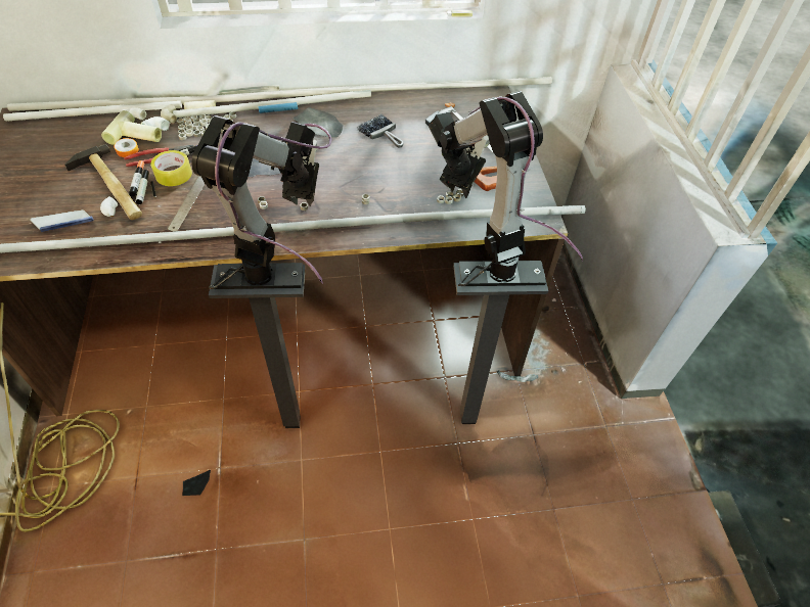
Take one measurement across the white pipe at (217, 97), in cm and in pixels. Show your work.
Physical span ≈ 173.0 cm
Edges: (8, 108), (552, 80)
Span in the image = √((552 − 8)² + (108 − 80)²) = 545 px
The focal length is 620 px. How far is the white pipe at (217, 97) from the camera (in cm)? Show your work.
Distance from the camera = focal length × physical span ÷ span in the image = 620 × 173.0 ÷ 545 = 196.8 cm
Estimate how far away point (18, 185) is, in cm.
173.1
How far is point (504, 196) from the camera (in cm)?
136.5
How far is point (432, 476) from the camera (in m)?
2.019
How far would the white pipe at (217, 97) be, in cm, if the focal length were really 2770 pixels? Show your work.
Distance from the camera = focal length × physical span ÷ span in the image = 2770 × 173.0 ÷ 545 = 879.3 cm
